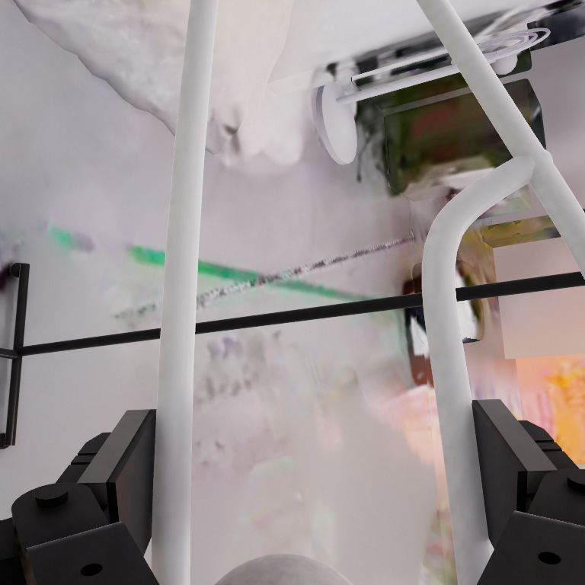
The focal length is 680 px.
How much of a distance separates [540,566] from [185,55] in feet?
0.49

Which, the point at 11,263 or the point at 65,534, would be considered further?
the point at 11,263

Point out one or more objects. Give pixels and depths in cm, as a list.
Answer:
- black clothes rail (151, 334): 129.7 cm
- white hanger (483, 193): 16.0 cm

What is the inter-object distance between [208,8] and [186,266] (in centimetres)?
7.7

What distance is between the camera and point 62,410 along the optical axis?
1.62m

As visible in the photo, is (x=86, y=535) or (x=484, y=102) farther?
(x=484, y=102)

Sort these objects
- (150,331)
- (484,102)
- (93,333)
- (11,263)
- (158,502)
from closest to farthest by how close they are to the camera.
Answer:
(158,502) → (484,102) → (150,331) → (11,263) → (93,333)

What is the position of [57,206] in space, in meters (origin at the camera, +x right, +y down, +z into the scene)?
(-0.587, -0.216, 1.695)

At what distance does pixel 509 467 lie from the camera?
0.383ft

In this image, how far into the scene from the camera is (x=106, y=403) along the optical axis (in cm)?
175.5

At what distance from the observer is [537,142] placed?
0.542ft

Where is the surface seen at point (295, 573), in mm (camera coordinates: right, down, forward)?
(2, 162, 392)

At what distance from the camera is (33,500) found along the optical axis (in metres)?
0.11

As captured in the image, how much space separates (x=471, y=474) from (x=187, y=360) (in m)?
0.06

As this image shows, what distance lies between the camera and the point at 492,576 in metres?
0.07

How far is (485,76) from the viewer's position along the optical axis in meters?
0.17

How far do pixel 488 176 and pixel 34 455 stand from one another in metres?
1.57

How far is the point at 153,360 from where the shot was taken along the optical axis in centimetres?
193.8
